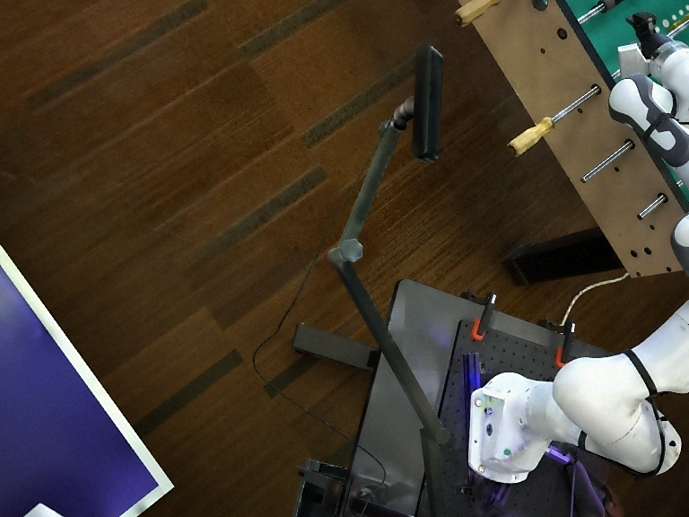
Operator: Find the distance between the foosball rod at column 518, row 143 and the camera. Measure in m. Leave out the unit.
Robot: 1.77
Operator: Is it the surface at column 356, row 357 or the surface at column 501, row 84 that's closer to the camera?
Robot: surface at column 356, row 357
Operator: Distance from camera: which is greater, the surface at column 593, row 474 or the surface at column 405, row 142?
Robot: surface at column 405, row 142
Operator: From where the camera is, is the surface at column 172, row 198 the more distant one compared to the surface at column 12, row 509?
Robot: yes
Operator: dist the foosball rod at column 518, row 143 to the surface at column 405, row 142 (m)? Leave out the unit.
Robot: 0.88
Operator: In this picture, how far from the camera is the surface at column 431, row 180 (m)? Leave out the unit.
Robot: 2.64
